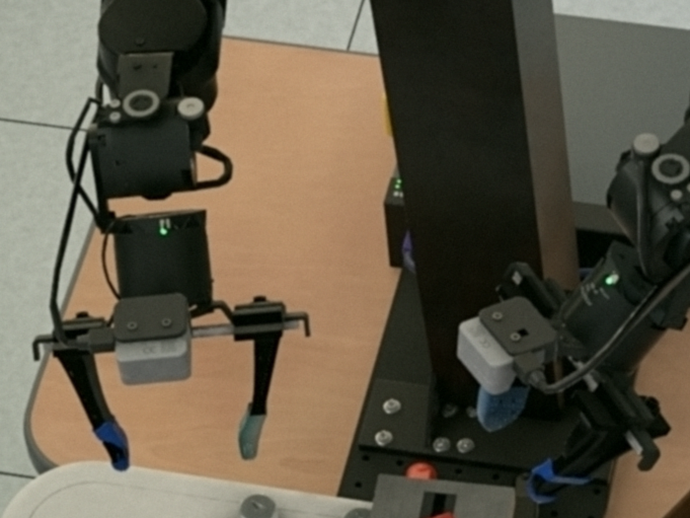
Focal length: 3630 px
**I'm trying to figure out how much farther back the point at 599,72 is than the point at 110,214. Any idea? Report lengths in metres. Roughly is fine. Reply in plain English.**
0.6 metres, approximately.

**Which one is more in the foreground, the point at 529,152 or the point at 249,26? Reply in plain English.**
Looks like the point at 529,152.

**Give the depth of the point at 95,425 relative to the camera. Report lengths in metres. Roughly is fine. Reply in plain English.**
That's 2.2 metres.

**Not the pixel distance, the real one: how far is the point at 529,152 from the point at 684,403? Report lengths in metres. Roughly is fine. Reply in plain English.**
It's about 0.4 metres.

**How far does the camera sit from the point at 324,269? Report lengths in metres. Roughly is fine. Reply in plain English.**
The point at 324,269 sits about 2.7 metres away.

